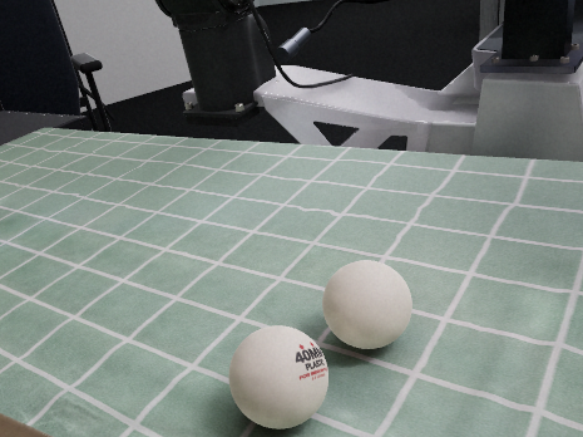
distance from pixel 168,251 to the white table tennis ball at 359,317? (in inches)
6.8 inches.
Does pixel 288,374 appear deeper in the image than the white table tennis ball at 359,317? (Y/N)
N.
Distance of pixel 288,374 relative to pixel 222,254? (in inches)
6.2 inches.
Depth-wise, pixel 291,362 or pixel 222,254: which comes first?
Pixel 291,362.
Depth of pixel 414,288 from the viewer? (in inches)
10.9 inches.
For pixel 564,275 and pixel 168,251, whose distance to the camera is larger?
Pixel 168,251.
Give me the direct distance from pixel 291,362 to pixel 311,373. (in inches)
0.4 inches.
